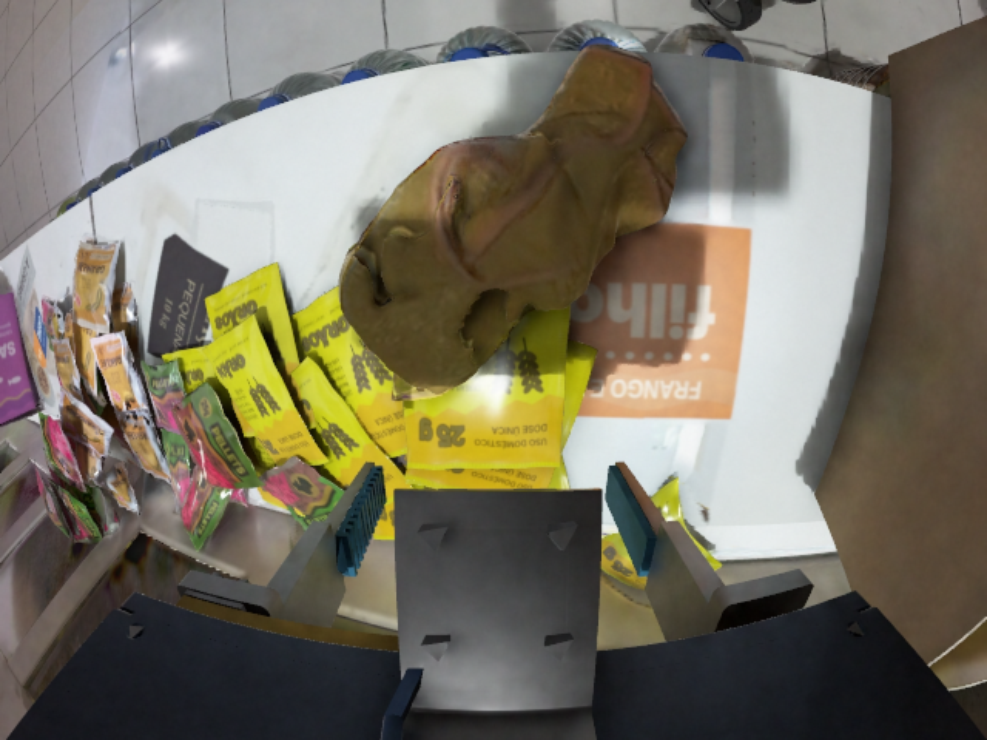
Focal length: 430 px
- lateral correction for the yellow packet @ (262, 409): Left.
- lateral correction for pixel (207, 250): Left.
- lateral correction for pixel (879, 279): Right.
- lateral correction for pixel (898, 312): Right.
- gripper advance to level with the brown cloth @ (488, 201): 1.4 in.
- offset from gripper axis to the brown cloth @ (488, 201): Left: 0.1 in, up: 4.3 in.
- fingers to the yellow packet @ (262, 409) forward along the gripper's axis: 3.5 in.
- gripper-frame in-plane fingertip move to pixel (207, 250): Left: 7.9 in, up: 4.0 in.
